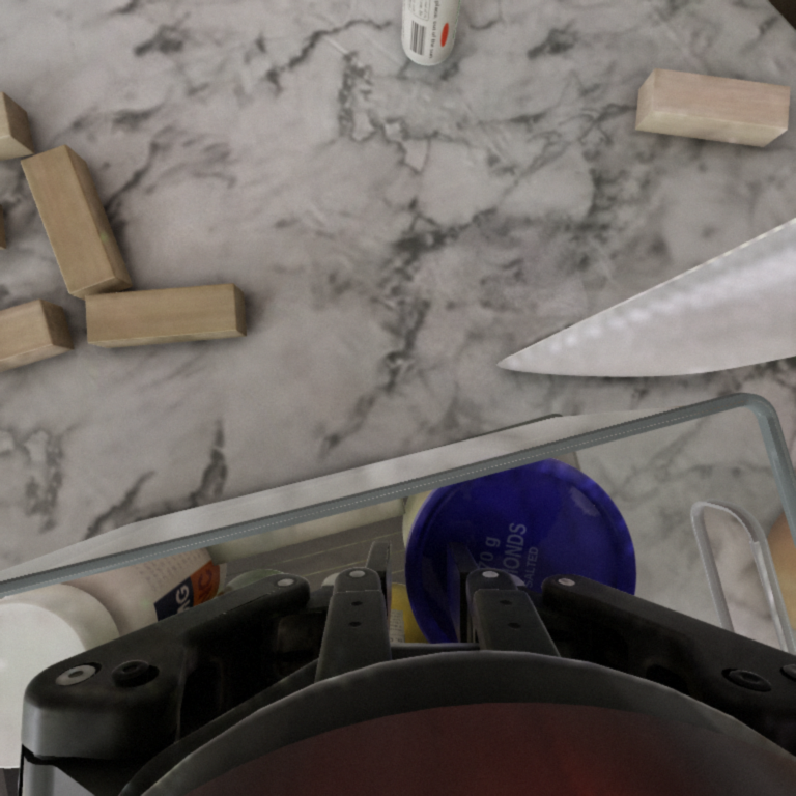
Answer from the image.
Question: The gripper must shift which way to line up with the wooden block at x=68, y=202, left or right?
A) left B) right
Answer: A) left

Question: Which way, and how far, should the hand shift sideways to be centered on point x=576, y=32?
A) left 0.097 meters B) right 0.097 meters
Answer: B) right 0.097 meters

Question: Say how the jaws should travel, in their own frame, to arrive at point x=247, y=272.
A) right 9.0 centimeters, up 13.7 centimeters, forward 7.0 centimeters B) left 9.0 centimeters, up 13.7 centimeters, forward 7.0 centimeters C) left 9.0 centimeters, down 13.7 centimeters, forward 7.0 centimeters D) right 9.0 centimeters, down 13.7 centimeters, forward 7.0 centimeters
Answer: B) left 9.0 centimeters, up 13.7 centimeters, forward 7.0 centimeters

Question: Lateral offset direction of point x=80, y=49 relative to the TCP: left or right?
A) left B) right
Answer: A) left

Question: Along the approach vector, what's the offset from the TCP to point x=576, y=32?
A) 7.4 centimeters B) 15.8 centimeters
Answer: A) 7.4 centimeters

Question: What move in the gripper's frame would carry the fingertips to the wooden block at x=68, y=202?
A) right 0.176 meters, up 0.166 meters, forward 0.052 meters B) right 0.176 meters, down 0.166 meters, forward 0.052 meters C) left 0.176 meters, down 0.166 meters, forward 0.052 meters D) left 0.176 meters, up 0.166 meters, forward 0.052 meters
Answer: D) left 0.176 meters, up 0.166 meters, forward 0.052 meters

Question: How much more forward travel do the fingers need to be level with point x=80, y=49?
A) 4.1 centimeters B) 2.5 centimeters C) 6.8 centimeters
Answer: C) 6.8 centimeters

